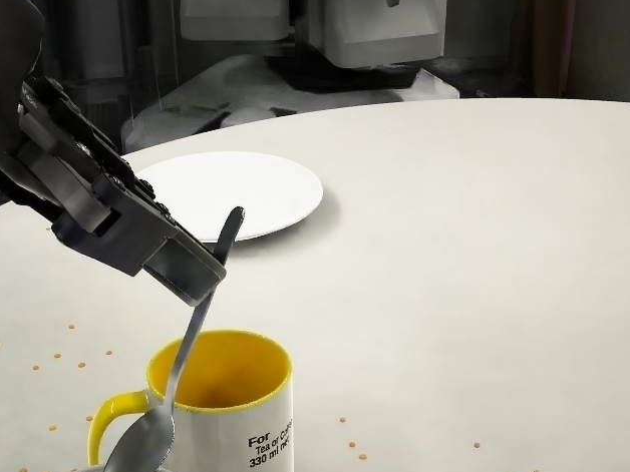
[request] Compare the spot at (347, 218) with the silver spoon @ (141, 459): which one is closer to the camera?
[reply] silver spoon @ (141, 459)
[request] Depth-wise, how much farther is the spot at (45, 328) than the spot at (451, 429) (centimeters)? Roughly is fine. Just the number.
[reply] 12
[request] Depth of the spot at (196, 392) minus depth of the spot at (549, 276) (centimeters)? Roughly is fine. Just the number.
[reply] -24
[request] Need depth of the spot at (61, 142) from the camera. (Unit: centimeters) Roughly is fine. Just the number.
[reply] 37
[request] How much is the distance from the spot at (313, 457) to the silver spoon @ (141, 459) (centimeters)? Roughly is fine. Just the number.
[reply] 23
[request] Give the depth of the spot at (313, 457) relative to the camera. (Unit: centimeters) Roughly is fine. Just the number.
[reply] 70
